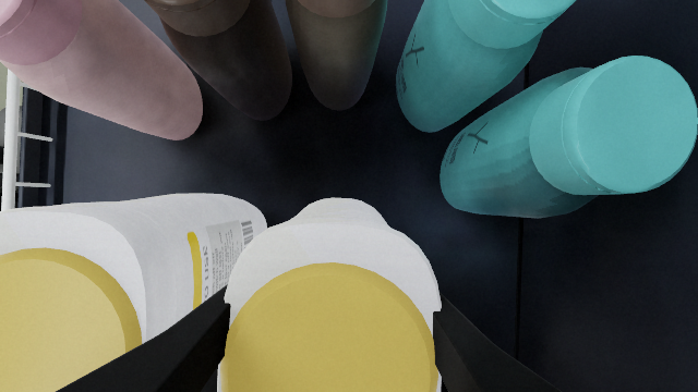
[request] Roughly how far is the teal bottle at pixel (433, 68) from the brown bottle at pixel (261, 54) in the actual scene in inches?
[reply] 2.9 inches
[request] The pink bottle at pixel (145, 70) — depth in inches?
[reply] 8.2 inches
[request] Can you tell how far the spot at pixel (411, 301) is from the camera in inches?
[reply] 3.6 inches
